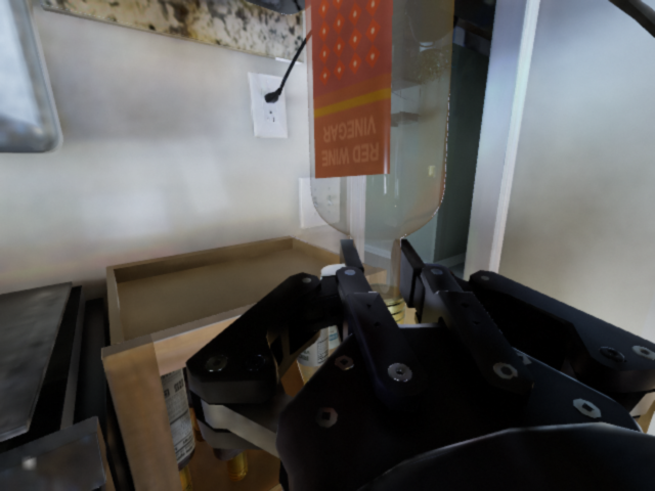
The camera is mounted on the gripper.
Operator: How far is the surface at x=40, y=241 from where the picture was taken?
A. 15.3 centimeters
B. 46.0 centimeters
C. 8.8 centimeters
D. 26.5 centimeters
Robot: B.
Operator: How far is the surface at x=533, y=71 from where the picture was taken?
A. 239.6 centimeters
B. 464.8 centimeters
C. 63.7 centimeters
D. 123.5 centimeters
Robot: D.
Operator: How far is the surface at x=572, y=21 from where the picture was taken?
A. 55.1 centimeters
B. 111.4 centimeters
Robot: B.
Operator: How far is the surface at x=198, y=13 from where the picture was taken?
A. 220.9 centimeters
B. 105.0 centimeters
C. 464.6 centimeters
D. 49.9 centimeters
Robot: D.
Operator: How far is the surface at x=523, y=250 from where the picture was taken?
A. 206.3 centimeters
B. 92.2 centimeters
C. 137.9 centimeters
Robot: C.
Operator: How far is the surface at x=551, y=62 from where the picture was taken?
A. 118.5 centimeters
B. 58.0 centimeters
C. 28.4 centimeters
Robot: A.
